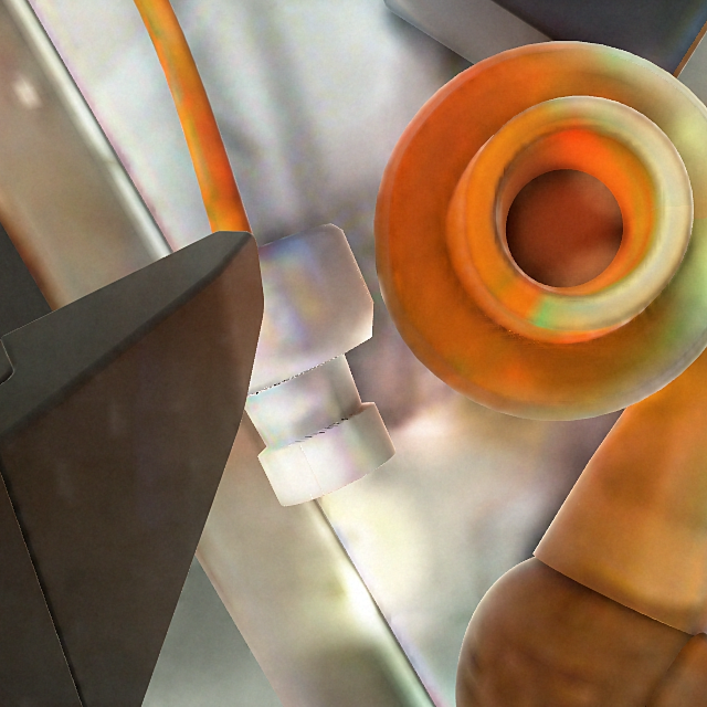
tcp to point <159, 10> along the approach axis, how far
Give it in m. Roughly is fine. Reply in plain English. The approach-axis offset between the TCP and point <159, 10> is 0.07 meters.
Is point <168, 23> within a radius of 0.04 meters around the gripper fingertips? No
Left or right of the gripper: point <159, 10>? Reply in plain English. From the hand's current position, point <159, 10> is to the left.
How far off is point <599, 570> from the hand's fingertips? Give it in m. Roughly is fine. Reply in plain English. The separation between the fingertips and point <599, 570> measures 0.06 meters.
